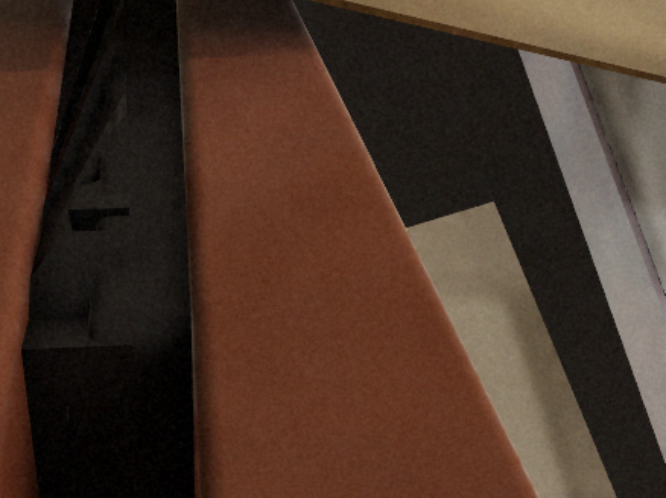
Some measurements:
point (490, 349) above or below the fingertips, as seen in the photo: below
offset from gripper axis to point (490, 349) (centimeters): 5.6 to the right / 8.7 down
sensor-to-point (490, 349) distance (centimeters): 18.9
